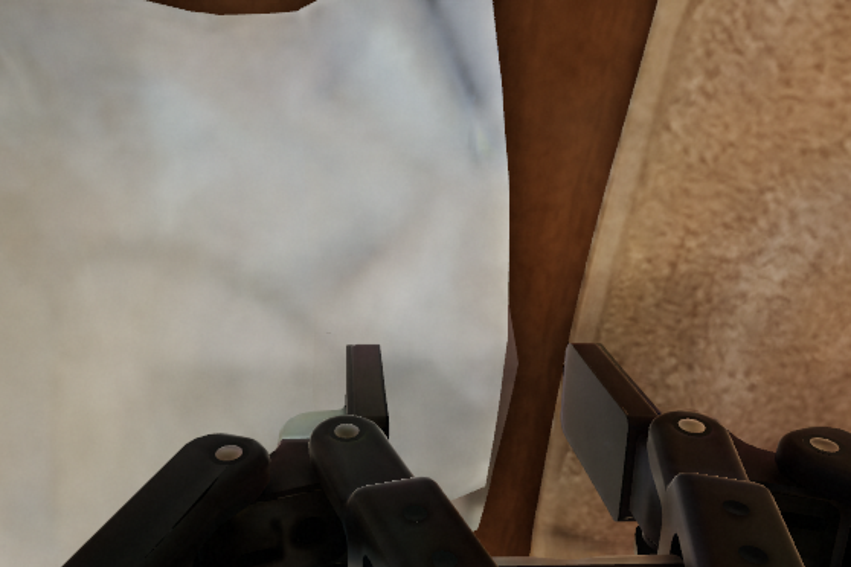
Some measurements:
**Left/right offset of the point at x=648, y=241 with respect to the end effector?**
4.6cm to the right

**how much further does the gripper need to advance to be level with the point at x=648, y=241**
about 2.1cm

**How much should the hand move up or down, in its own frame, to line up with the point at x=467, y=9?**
7.9cm up

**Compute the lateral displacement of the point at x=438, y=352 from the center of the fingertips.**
0.5cm to the left

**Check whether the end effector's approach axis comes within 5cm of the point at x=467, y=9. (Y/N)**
N

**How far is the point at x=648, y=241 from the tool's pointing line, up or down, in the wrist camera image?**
2.7cm up

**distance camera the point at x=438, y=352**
about 18.5cm

